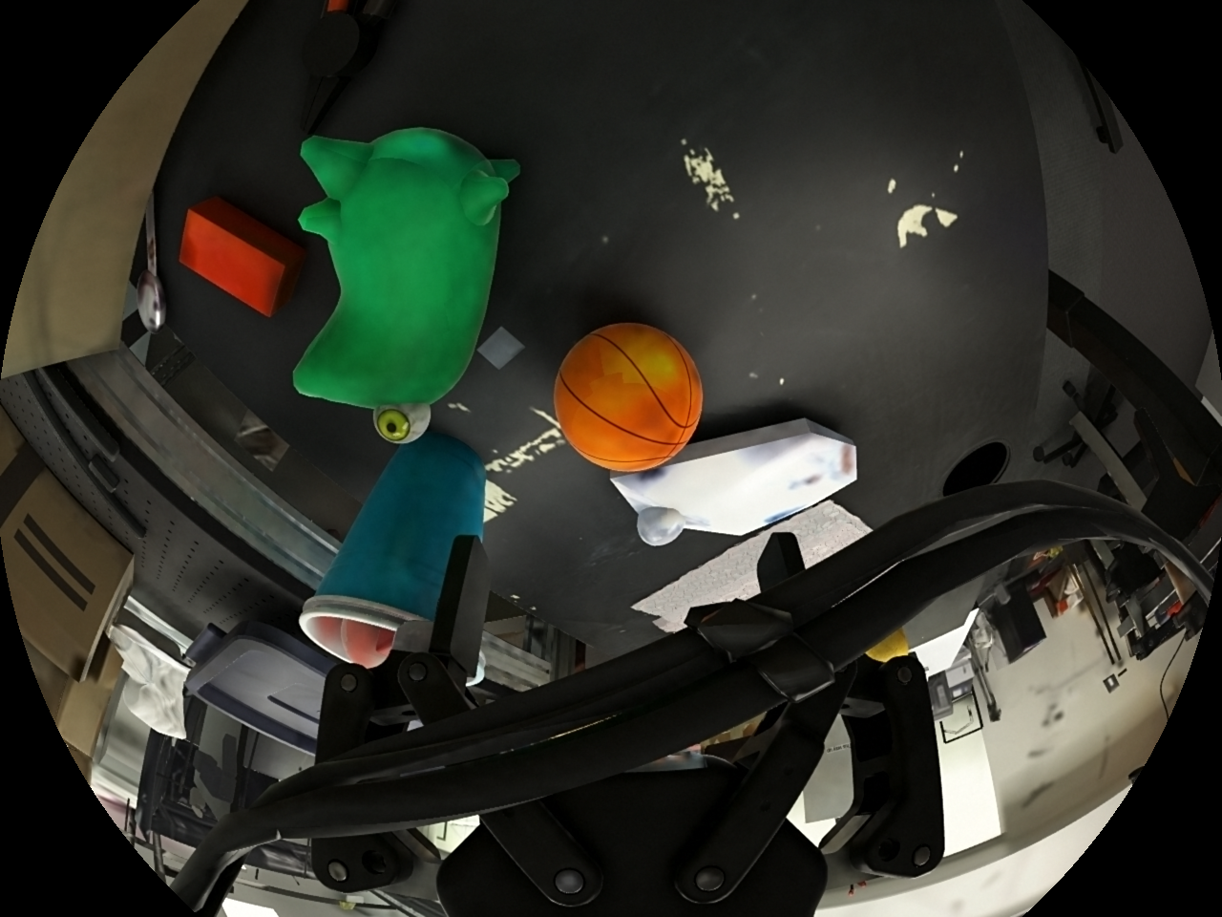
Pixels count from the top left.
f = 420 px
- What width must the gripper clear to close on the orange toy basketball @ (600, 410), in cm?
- About 5.9 cm across.
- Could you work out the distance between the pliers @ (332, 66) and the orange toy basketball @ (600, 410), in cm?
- Roughly 17.8 cm in a straight line.
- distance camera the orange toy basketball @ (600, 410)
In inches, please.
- 6.0 in from the camera.
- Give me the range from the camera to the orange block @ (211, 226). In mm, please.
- 115 mm, roughly.
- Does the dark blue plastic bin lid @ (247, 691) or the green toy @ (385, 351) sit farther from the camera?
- Looks like the dark blue plastic bin lid.
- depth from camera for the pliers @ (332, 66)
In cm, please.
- 8.5 cm.
